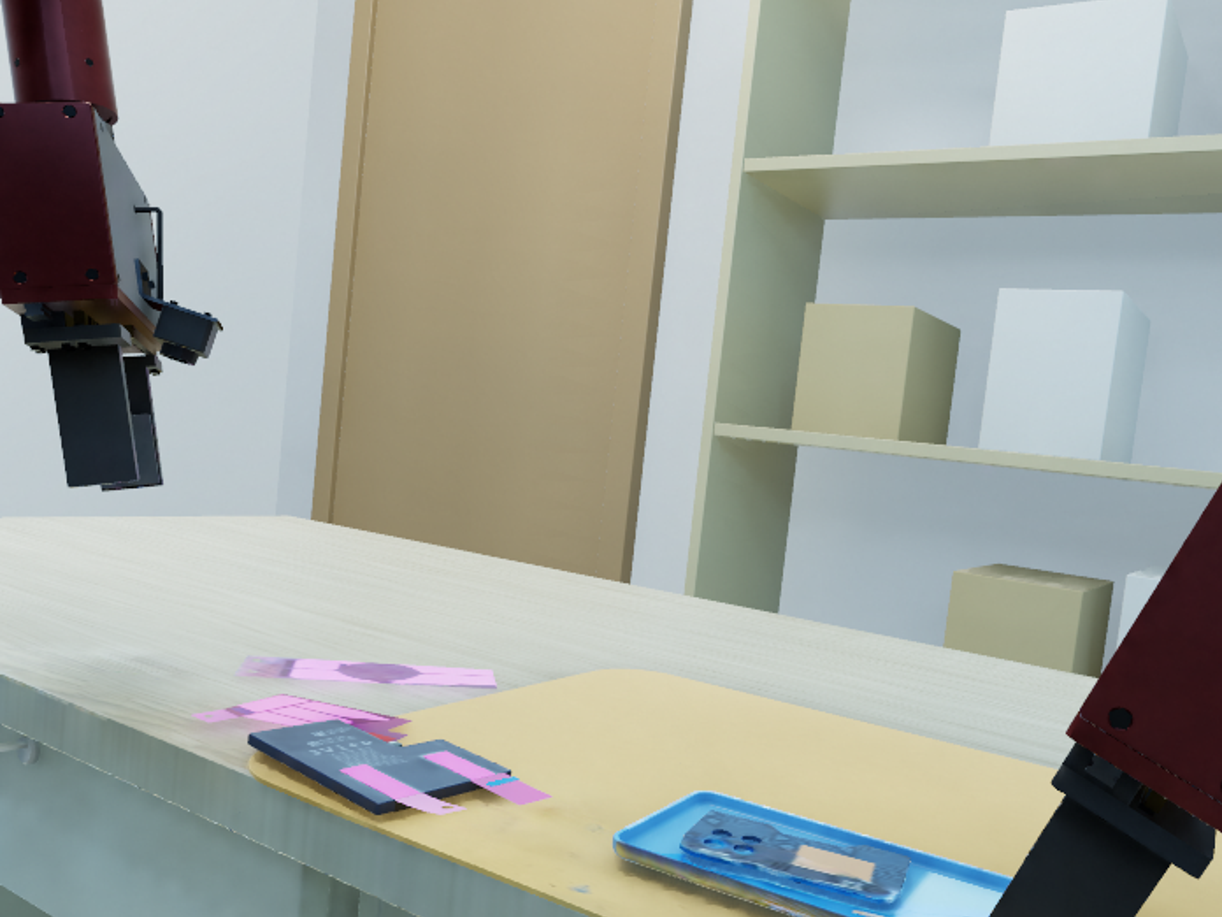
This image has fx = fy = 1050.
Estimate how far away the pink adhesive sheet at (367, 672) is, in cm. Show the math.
Actual size ≈ 13.5 cm
Edges: (240, 665), (494, 680)
Apparent size = sqrt((494 - 240)^2 + (680 - 665)^2) = 254 px
Depth = focal length * actual size / apparent size = 1050 * 13.5 / 254 = 55.8 cm
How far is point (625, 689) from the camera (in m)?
0.606
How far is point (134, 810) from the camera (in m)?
0.485
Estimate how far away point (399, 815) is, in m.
0.381
